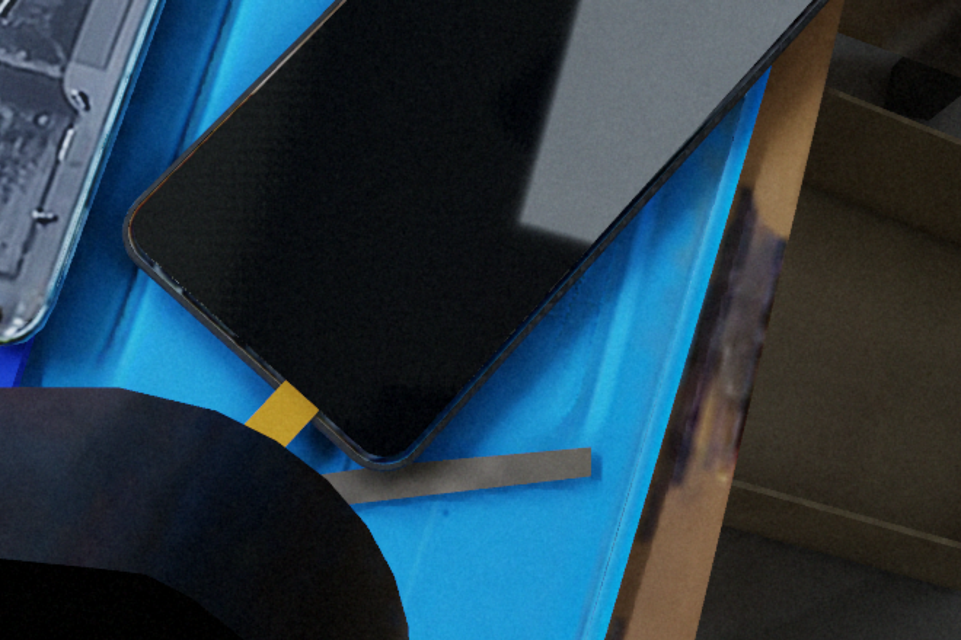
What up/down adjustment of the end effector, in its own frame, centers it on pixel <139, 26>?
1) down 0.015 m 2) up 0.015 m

2

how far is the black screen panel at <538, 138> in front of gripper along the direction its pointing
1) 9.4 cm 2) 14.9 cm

2

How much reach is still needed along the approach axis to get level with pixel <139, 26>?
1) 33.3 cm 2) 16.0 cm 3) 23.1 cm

2

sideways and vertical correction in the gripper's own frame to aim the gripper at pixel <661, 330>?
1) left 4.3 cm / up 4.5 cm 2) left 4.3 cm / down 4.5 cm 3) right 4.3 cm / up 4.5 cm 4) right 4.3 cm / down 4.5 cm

4

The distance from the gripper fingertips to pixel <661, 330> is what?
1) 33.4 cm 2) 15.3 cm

2

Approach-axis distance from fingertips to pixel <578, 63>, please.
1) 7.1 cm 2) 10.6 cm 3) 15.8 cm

3

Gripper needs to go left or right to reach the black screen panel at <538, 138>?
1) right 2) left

1

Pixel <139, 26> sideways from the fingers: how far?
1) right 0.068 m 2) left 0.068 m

2

